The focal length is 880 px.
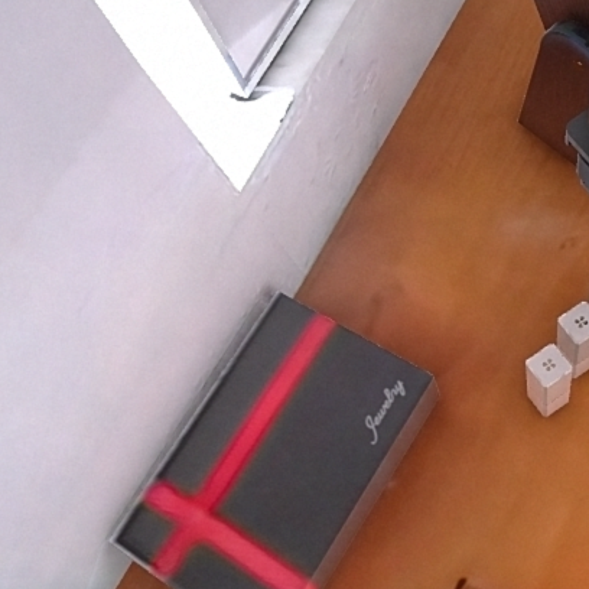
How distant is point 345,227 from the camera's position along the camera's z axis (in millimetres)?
682

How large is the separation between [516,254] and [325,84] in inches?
7.28

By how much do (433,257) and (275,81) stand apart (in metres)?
0.177

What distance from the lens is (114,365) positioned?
0.519m

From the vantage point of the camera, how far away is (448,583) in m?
0.567

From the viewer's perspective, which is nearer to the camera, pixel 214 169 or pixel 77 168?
pixel 77 168

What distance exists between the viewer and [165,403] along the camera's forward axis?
0.581 metres

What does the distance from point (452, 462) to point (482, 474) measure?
0.073ft

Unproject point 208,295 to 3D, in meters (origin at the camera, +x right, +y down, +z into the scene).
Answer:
(-0.054, 0.001, 0.572)

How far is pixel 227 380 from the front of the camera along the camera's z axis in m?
0.605

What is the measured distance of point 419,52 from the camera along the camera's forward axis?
69.4 cm

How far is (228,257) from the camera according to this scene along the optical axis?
573 millimetres

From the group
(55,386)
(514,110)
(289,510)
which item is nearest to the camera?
(55,386)

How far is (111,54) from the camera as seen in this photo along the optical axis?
16.50 inches

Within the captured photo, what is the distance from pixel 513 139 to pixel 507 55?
0.076 m

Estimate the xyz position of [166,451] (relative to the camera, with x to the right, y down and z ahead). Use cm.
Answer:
(-8.7, 10.8, 60.8)

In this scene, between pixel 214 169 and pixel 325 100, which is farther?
pixel 325 100
